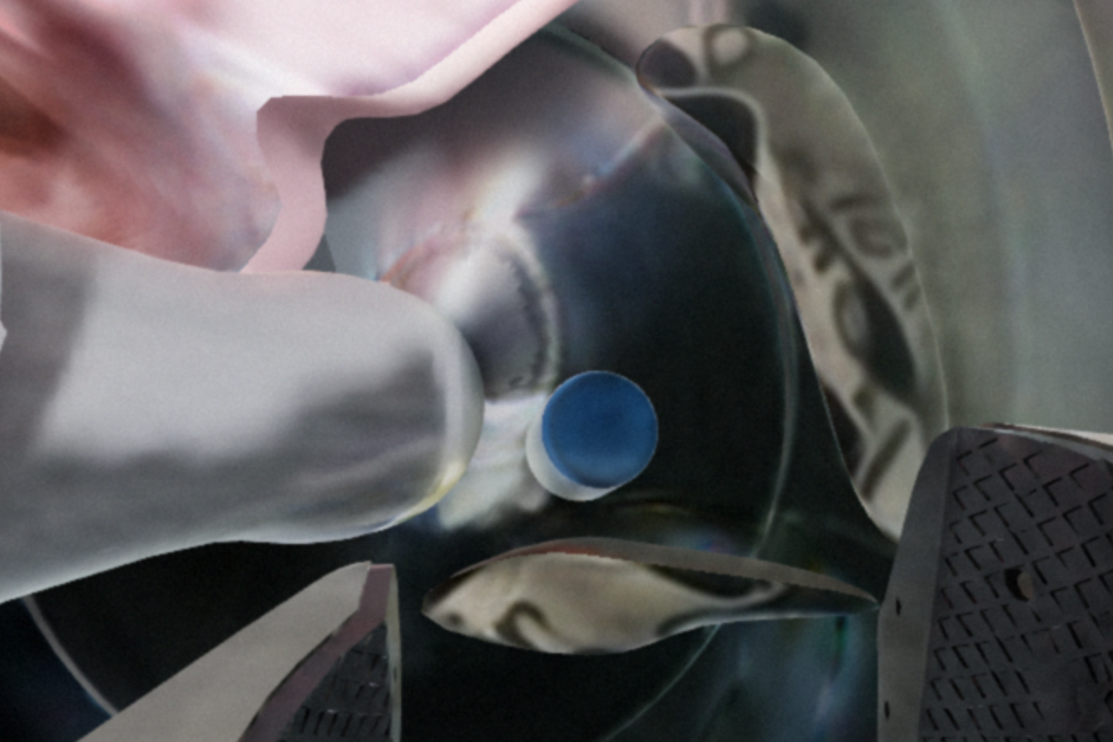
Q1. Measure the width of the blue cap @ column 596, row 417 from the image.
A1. 4 centimeters

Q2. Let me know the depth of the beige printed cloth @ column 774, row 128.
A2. 15 centimeters

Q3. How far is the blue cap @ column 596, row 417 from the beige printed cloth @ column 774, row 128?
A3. 10 centimeters

